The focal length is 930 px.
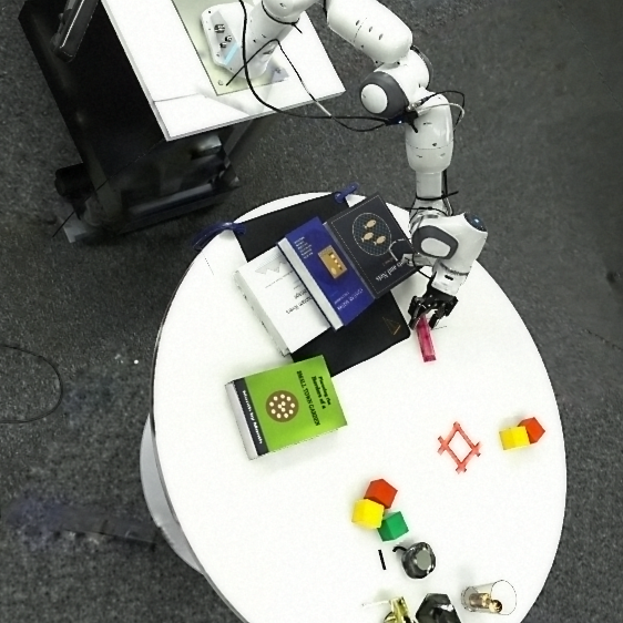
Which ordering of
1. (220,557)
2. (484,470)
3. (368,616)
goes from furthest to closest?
(484,470)
(368,616)
(220,557)

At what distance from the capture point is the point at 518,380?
2.61m

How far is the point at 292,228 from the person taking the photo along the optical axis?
7.778 feet

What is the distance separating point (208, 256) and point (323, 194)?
40.6cm

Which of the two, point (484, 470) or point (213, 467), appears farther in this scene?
point (484, 470)

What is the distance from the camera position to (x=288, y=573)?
2.09 m

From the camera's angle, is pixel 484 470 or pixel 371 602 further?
pixel 484 470

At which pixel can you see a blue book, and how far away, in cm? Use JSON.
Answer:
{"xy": [337, 277], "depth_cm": 231.6}

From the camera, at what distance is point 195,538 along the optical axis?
2003 mm

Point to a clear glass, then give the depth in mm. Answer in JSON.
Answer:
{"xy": [493, 598], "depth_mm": 2287}

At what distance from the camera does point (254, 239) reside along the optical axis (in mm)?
2301

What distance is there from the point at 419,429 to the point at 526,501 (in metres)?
0.36

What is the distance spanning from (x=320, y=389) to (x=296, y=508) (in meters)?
0.27

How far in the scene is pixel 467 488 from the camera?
241.0 cm

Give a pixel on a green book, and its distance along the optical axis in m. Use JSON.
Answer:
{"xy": [259, 405], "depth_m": 2.121}

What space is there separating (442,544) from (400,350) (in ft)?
1.57

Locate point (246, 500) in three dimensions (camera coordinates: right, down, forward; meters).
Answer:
(-0.145, 0.415, 2.089)

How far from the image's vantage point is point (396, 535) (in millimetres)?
2201

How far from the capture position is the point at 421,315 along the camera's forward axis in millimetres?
2427

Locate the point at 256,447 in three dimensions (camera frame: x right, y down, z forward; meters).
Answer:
(-0.123, 0.299, 2.086)
